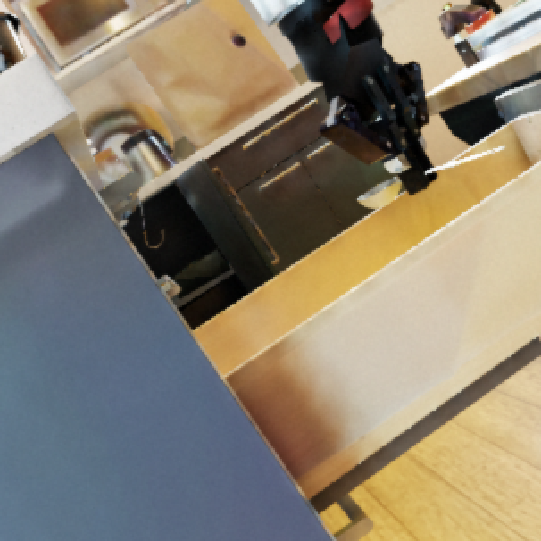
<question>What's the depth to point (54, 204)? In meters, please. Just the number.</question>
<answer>0.471</answer>
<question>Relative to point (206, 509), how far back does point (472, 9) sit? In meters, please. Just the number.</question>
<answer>0.605</answer>
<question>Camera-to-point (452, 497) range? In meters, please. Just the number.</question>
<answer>1.638</answer>
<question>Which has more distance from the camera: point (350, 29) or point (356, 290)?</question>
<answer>point (350, 29)</answer>
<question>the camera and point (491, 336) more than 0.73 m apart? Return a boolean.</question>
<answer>False</answer>
